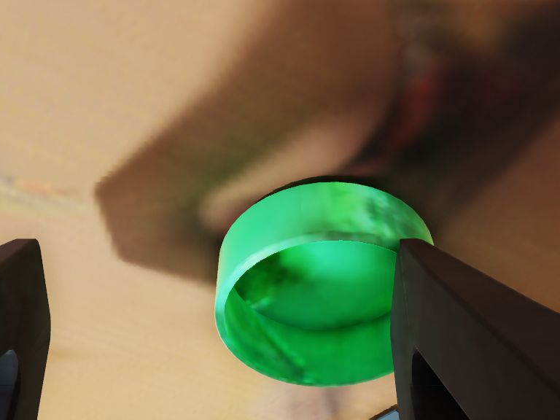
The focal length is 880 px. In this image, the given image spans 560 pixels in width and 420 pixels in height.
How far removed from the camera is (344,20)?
0.097 meters

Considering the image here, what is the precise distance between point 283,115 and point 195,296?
0.113ft

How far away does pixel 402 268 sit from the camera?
0.103 meters

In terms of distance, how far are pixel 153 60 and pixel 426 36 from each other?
3.1 cm

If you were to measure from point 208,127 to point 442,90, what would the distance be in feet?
0.093

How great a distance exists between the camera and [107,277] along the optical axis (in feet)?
0.408

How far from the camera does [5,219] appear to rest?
0.117 meters

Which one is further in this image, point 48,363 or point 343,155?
point 48,363

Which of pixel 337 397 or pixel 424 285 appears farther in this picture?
pixel 337 397

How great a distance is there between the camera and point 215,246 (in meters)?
0.120

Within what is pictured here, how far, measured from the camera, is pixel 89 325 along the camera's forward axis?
5.18 inches

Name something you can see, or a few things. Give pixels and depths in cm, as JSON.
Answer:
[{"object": "green bottle cap", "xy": [295, 313], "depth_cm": 12.7}]

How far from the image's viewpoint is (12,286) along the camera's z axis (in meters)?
0.093

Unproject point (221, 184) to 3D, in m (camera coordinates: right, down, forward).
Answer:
(-0.008, -0.003, 0.113)

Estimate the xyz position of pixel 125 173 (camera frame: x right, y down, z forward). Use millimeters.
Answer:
(-20, -5, 112)

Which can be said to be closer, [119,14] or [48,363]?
[119,14]

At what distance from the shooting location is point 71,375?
14.0 cm

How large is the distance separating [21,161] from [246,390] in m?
0.055
